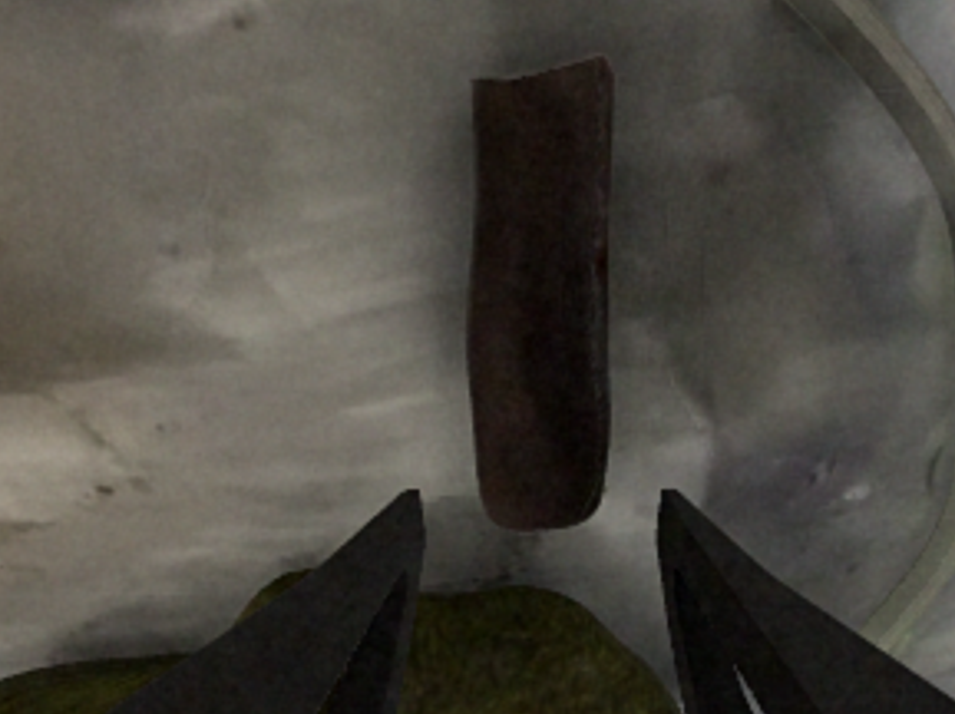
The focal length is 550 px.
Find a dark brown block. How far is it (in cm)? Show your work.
Position in the image: (553, 342)
Endpoints: (466, 291), (611, 293)
Apparent size = sqrt((611 - 466)^2 + (293 - 291)^2) = 145 px
True size ≈ 2.8 cm
Depth = focal length * true size / apparent size = 550 * 2.8 / 145 = 10.6 cm
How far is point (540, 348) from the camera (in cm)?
10.5
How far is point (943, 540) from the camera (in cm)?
18.0
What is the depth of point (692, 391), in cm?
14.6
